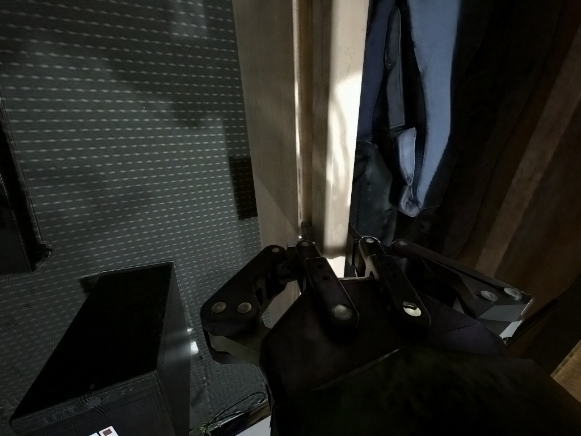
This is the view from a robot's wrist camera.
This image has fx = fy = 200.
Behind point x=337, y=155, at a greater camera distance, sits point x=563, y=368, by 4.3 cm.
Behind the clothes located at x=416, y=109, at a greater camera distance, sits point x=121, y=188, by 45.7 cm.
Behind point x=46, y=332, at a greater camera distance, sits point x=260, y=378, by 63.4 cm.
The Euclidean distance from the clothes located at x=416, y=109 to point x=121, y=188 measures 85.1 cm.
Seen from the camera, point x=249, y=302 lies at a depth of 8.2 cm.
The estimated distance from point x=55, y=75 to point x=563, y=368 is 105.2 cm.
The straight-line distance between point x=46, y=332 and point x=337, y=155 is 122.7 cm.
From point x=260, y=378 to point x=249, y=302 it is 169.8 cm.
